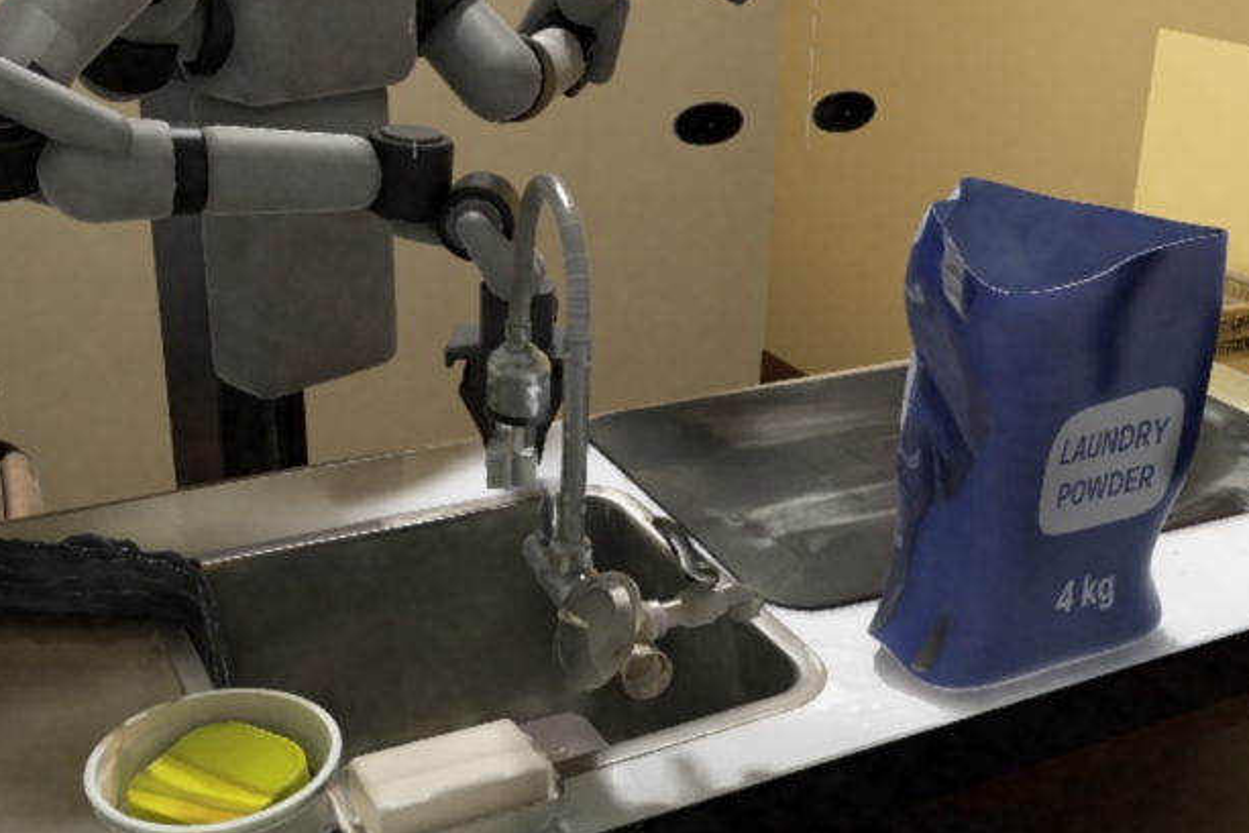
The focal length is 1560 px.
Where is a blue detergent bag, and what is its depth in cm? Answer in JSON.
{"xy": [1072, 365], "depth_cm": 93.5}
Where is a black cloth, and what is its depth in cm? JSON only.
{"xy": [74, 591], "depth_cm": 106.8}
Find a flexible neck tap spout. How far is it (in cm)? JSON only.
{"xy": [518, 355], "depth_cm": 108.2}
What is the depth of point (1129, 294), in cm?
93.2
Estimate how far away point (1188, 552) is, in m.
1.205
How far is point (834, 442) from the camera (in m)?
1.371
